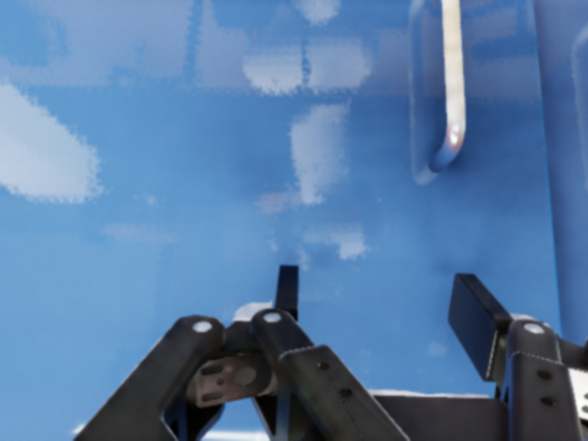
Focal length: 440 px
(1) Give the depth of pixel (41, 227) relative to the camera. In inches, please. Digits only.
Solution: 7.4
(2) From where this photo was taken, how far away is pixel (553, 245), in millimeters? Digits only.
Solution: 188
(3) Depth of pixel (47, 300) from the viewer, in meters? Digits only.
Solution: 0.182
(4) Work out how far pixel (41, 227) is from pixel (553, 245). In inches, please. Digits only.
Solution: 8.7
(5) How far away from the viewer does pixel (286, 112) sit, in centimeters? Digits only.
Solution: 20.2
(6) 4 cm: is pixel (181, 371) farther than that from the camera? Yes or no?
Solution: yes
